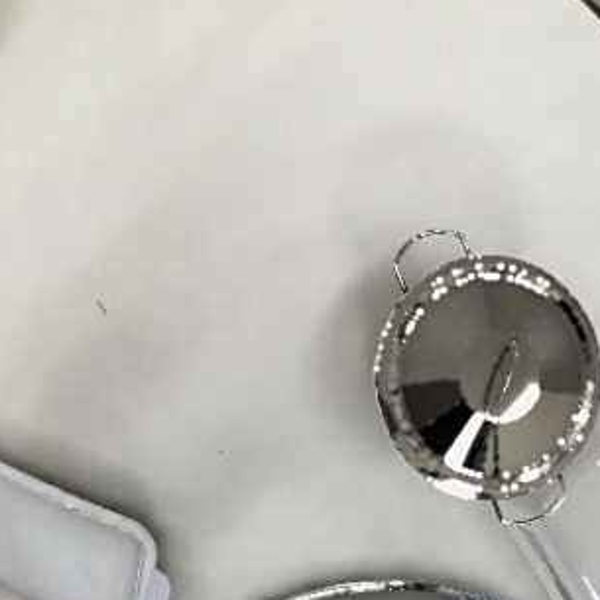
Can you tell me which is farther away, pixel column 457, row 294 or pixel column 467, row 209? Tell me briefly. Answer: That's pixel column 467, row 209.
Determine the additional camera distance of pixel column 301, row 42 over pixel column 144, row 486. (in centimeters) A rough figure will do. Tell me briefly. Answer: That's about 5 cm.
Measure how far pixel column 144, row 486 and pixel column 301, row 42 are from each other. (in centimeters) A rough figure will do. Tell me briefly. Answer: It's about 29 cm.
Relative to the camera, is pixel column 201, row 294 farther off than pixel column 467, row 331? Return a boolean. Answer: True
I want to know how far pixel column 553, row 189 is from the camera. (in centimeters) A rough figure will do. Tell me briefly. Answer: It's 26 cm away.
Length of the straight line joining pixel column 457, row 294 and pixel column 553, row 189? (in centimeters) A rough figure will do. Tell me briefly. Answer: I get 14 cm.
